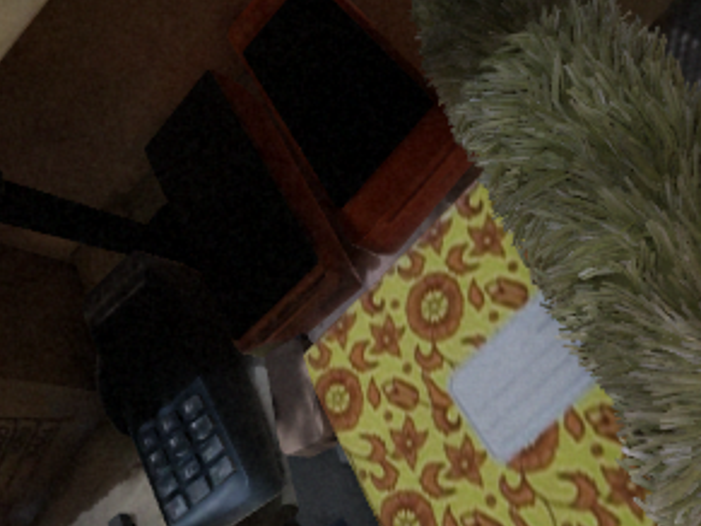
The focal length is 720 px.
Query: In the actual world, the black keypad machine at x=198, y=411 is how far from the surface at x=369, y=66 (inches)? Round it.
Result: As the crow flies, the black keypad machine at x=198, y=411 to the surface at x=369, y=66 is 9 inches.
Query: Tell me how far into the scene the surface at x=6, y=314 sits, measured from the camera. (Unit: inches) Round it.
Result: The distance from the camera to the surface at x=6, y=314 is 21 inches.
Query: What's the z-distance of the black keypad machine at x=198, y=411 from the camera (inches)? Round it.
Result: The depth of the black keypad machine at x=198, y=411 is 16 inches.
